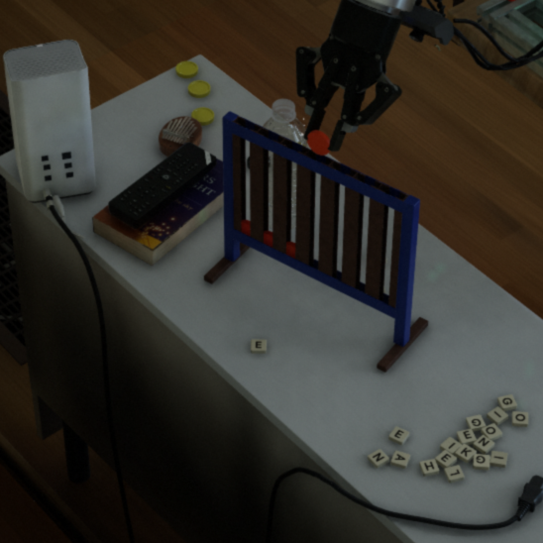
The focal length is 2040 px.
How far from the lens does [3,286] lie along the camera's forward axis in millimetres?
3498

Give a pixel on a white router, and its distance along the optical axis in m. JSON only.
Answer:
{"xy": [45, 157], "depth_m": 2.653}

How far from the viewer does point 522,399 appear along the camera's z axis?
2469mm

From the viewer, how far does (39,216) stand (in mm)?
2747

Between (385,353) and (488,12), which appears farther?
(488,12)

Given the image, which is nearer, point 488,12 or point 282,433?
point 282,433

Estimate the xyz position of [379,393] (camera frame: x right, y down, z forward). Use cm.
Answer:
(13.1, 14.9, 247.5)

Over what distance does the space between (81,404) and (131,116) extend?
16.94 inches

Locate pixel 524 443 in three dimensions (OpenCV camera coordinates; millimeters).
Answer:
(301, 204, 2420)

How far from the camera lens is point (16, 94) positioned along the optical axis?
8.446ft

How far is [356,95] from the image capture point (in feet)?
7.762

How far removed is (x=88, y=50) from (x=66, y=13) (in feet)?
0.414

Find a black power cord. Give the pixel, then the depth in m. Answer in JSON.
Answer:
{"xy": [535, 484], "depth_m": 2.354}

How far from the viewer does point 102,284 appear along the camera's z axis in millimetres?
2686

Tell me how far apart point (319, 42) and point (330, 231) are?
1.563 meters

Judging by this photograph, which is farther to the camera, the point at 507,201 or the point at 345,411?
the point at 507,201

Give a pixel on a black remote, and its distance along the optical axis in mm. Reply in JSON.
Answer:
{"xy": [157, 184], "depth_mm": 2659}

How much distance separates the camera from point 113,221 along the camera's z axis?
2.647m

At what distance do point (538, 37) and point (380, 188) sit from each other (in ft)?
1.570

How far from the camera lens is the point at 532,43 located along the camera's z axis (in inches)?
107.10
